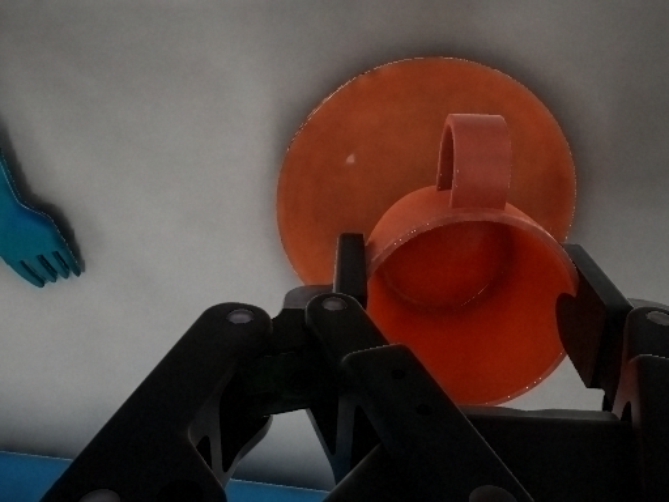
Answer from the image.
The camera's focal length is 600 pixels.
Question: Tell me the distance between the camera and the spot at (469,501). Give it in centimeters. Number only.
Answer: 7.2

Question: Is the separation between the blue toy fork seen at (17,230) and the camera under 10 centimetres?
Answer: No.

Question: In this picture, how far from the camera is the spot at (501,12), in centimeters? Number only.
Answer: 18.5

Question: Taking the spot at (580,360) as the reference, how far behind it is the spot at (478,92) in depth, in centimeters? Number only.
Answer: 4.6

